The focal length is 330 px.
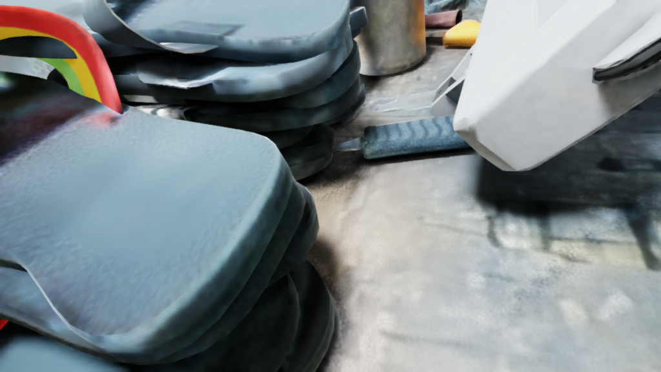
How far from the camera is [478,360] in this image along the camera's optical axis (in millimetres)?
118

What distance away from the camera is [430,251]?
15.7 cm

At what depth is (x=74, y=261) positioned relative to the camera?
94 millimetres

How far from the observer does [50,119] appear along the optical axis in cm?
15.8

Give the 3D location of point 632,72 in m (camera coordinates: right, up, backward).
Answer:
(0.087, 0.033, -0.096)

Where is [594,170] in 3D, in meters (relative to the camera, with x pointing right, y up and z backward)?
(0.137, 0.008, -0.172)

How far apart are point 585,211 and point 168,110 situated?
0.687ft

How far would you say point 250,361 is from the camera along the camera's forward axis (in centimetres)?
10.1

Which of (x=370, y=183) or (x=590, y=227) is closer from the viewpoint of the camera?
(x=590, y=227)

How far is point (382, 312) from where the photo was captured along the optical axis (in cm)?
13.9

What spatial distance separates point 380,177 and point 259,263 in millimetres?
127

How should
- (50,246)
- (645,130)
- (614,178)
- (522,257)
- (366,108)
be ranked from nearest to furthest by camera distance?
(50,246)
(522,257)
(614,178)
(645,130)
(366,108)

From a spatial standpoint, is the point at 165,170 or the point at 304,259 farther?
the point at 304,259

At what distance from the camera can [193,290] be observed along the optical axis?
0.07 m

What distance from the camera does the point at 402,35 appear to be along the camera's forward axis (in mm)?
288

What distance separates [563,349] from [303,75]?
144 millimetres

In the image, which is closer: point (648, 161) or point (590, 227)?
point (590, 227)

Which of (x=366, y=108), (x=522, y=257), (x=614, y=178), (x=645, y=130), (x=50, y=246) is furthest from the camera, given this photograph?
(x=366, y=108)

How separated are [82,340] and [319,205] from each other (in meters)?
0.13

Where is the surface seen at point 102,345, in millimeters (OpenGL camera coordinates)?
(-50, -35, -73)

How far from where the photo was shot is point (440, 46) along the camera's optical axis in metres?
0.34

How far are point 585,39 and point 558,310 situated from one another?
95 millimetres

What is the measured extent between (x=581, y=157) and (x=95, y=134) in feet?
0.79
